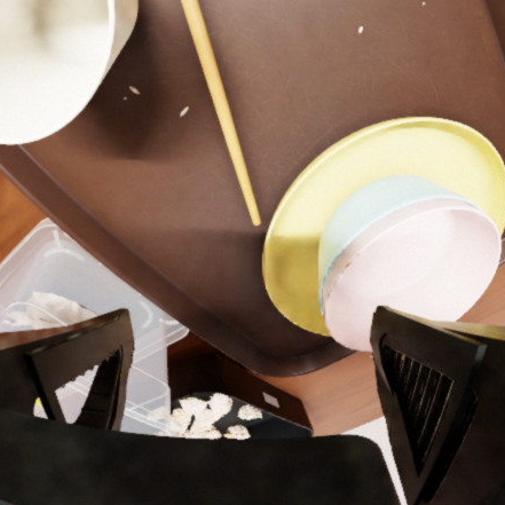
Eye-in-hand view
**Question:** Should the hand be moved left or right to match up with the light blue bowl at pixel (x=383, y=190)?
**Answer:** Right.

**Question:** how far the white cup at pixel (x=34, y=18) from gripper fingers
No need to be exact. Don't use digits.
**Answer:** Seven inches.

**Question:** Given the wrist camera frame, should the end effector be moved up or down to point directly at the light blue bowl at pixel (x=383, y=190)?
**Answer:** Up.

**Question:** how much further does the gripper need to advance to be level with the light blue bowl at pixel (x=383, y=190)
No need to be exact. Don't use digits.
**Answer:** Four inches.

